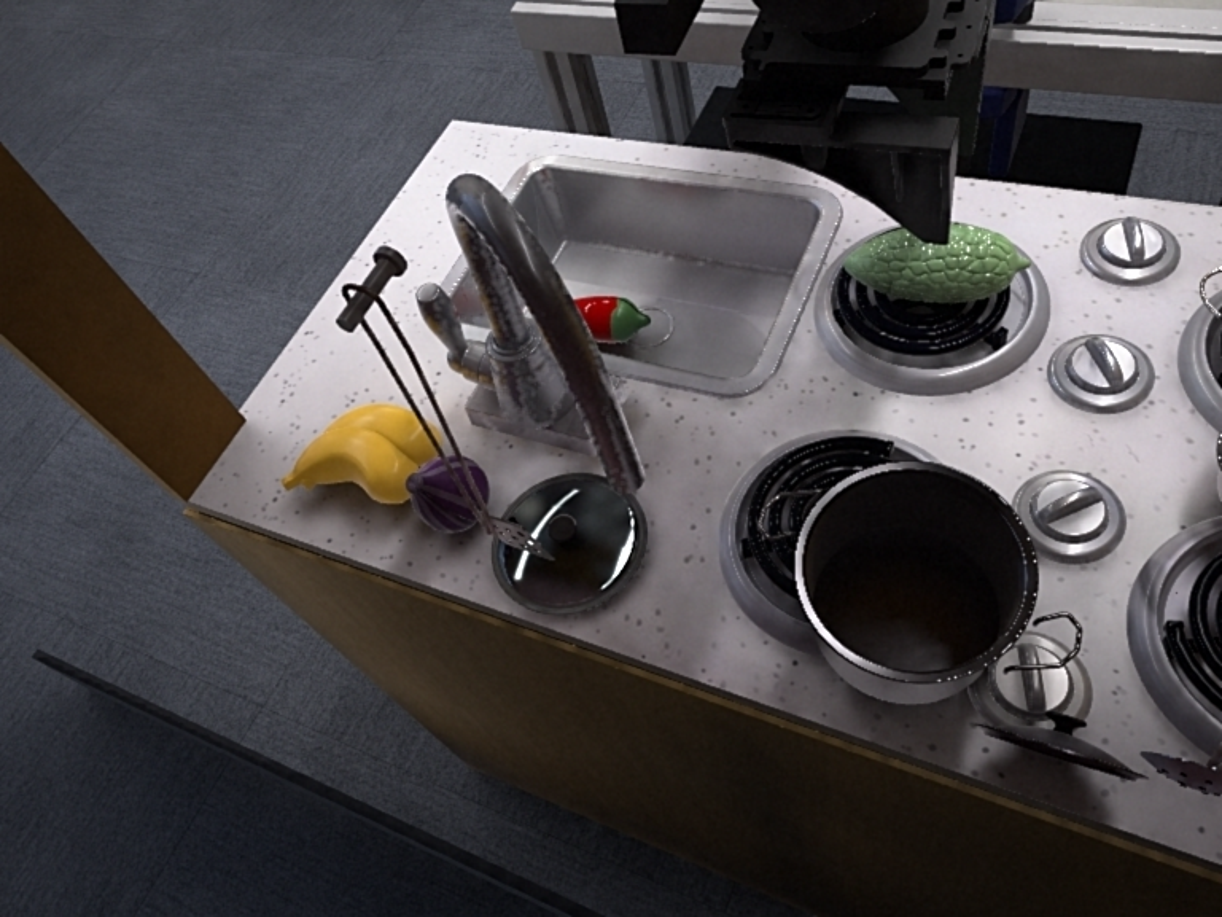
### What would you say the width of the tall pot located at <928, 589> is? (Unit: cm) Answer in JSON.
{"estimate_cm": 9.5}

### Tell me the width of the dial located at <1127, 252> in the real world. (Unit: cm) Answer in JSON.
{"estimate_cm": 3.5}

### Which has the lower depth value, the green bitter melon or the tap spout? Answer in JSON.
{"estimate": "tap spout"}

